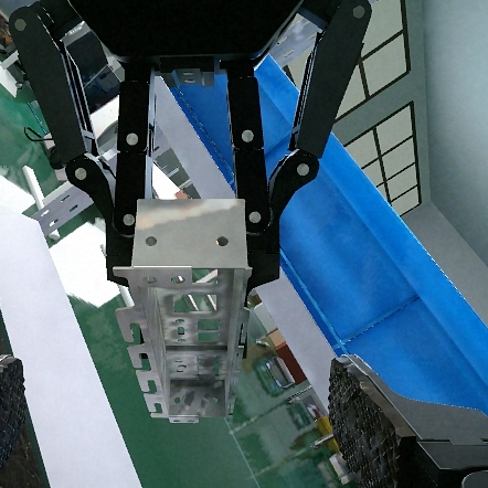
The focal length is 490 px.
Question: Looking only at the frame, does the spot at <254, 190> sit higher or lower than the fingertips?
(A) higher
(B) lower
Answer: A

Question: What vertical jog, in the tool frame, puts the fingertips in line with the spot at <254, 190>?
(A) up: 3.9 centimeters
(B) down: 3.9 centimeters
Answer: A

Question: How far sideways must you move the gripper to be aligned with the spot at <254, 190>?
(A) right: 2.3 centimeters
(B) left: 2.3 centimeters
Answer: A

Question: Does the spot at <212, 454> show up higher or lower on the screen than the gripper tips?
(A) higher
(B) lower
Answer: B

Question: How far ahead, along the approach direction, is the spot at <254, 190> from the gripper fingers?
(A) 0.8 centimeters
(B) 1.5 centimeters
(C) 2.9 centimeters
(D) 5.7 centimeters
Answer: D

